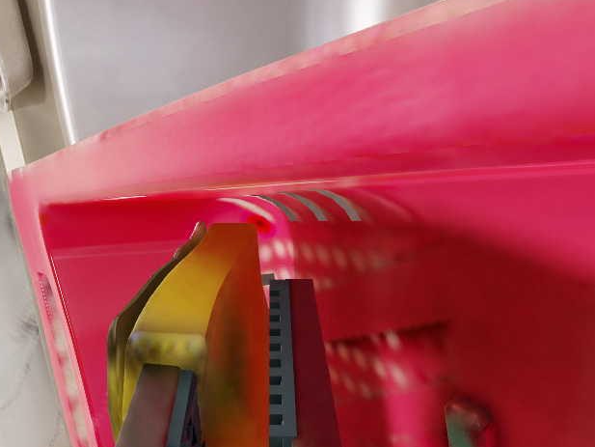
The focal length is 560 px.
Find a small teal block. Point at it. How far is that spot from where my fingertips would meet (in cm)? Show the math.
Where the fingertips would meet: at (243, 326), depth: about 12.2 cm
Small teal block: at (476, 427), depth: about 14.3 cm
Forward = object depth - fingertip depth = 14.3 - 12.2 = 2.1 cm
Right of the fingertips: about 5.8 cm
Down from the fingertips: about 3.1 cm
Straight-line distance = sqrt(forward^2 + right^2 + down^2) = sqrt(2.1^2 + 5.8^2 + 3.1^2) = 6.9 cm
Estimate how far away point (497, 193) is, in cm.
12.2
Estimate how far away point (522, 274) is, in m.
0.129
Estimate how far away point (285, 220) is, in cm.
20.5
